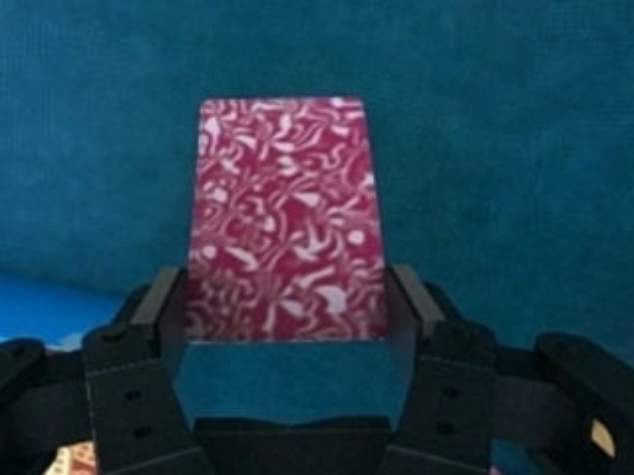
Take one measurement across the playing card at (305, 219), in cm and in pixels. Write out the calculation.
True span ≈ 5.7 cm
Edges: (192, 221), (377, 218)
Span in pixels = √((377 − 192)² + (221 − 218)²) = 185 px
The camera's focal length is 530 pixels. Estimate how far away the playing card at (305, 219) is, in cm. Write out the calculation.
Distance = focal length × true span / span in pixels = 530 × 5.7 / 185 = 16.3 cm
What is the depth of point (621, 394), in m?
0.09
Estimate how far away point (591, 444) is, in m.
0.10
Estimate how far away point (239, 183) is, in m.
0.17
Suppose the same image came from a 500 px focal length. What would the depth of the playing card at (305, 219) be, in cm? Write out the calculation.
Distance = focal length × true span / span in pixels = 500 × 5.7 / 185 = 15.4 cm
